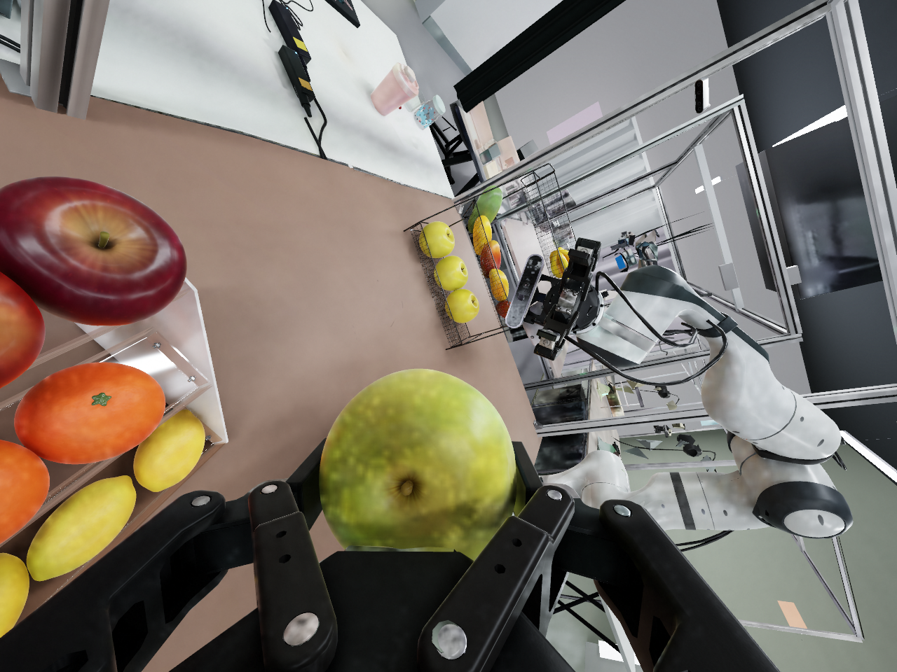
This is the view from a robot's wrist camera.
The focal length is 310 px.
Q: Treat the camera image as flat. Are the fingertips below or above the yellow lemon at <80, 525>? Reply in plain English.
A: In the camera image, the fingertips are above the yellow lemon at <80, 525>.
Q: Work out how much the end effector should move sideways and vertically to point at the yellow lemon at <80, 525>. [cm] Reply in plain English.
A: 31.3 cm left and 12.4 cm down in the gripper frame.
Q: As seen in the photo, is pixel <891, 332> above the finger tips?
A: Yes.
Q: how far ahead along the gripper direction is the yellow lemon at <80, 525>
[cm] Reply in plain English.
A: 9.5 cm from the fingertips.
